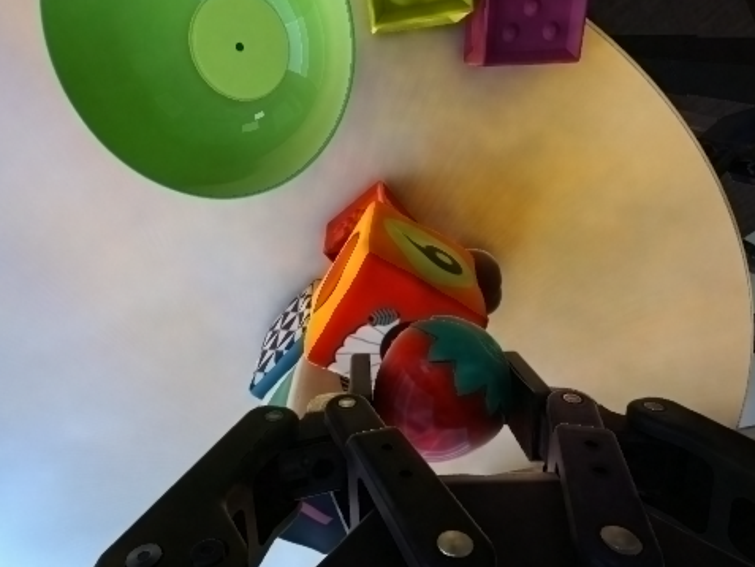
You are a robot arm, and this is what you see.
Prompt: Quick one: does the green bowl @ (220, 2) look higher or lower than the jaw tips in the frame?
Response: Higher.

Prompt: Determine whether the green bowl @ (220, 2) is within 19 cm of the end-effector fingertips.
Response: No.

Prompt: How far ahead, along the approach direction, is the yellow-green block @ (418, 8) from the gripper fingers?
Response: 11.7 cm.

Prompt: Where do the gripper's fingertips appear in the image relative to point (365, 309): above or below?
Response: Below.

